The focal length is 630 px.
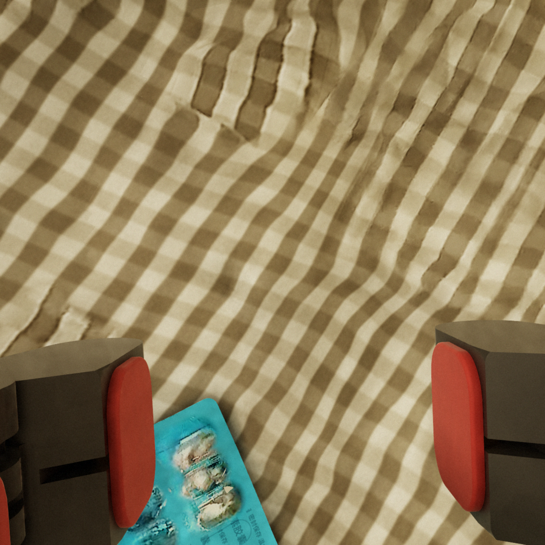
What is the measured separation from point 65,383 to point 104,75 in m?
0.17

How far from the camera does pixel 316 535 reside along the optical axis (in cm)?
29.2

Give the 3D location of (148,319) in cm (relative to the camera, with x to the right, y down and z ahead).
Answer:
(-5.3, 2.0, 27.1)

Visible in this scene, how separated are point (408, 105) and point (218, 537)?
20.9cm

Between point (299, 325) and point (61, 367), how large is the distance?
161mm

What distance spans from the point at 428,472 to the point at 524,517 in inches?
6.40

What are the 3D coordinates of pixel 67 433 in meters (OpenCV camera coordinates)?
(-0.040, 0.031, 0.121)

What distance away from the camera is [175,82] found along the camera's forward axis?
0.843 ft

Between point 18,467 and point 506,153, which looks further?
point 506,153

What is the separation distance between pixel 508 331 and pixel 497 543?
164mm

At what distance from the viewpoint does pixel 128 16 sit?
260mm

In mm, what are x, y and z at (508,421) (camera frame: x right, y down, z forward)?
(46, 29, 122)

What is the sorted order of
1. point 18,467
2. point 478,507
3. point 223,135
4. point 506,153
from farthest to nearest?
point 506,153
point 223,135
point 478,507
point 18,467

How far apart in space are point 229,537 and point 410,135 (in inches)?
7.72

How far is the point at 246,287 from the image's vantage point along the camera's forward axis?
0.897 feet

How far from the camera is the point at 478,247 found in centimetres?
27.9

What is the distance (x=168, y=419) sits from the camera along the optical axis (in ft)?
0.88

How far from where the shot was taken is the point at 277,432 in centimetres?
28.2

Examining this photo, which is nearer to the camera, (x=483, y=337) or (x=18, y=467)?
(x=18, y=467)

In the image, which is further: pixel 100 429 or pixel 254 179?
pixel 254 179

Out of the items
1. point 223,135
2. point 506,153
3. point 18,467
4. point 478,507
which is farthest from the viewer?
point 506,153

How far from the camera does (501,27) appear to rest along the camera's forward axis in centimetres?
27.1

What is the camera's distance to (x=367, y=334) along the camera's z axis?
292 millimetres
